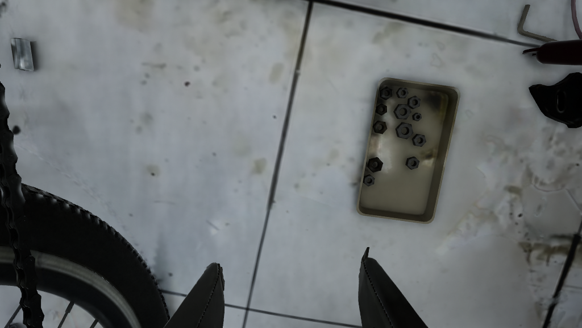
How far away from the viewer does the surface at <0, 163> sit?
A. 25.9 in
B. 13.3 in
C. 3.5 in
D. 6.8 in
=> D.
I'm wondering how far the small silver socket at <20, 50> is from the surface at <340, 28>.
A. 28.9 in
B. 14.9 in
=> B.
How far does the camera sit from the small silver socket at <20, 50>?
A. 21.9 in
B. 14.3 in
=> B.
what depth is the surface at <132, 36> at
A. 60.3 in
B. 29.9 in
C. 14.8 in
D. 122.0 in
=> C.
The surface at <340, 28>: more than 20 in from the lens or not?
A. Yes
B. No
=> B.
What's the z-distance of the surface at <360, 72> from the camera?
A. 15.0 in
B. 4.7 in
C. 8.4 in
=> A.
